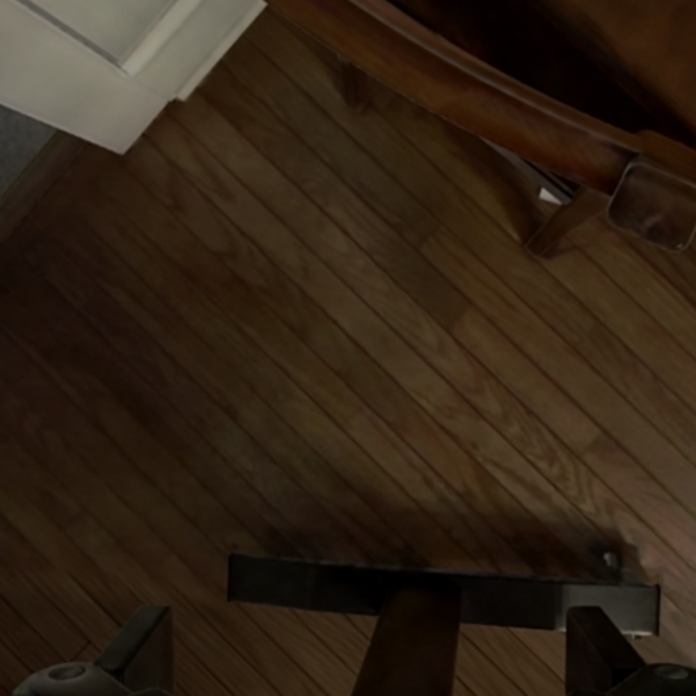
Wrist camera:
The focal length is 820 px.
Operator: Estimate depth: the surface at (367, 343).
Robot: Approximately 1300 millimeters.
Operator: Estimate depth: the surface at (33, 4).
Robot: Approximately 941 millimeters.
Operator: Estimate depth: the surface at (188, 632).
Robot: Approximately 1374 millimeters.
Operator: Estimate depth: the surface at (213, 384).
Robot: Approximately 1344 millimeters.
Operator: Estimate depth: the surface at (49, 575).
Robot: Approximately 1408 millimeters.
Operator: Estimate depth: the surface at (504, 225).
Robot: Approximately 1256 millimeters.
